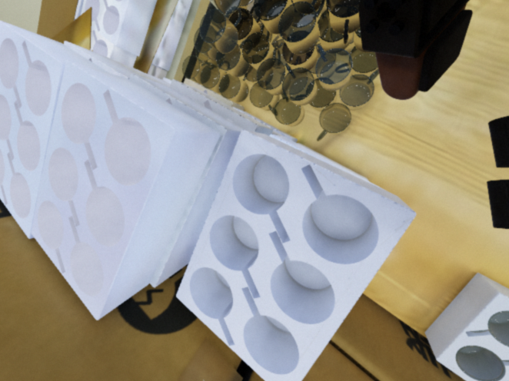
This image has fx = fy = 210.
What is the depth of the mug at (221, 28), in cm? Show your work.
Physical size ≈ 6.7 cm
Opposite edges: (200, 25), (237, 31)
Size in the image = √((237 - 200)² + (31 - 25)²) = 37 px
Depth = focal length × physical size / size in the image = 210 × 6.7 / 37 = 38.0 cm
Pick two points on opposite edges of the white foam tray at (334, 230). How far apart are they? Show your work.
Physical size ≈ 14.9 cm
Opposite edges: (210, 208), (353, 306)
Size in the image = √((353 - 210)² + (306 - 208)²) = 173 px
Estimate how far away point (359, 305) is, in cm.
40.1
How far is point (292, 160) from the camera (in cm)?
17.5
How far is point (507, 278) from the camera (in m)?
0.336
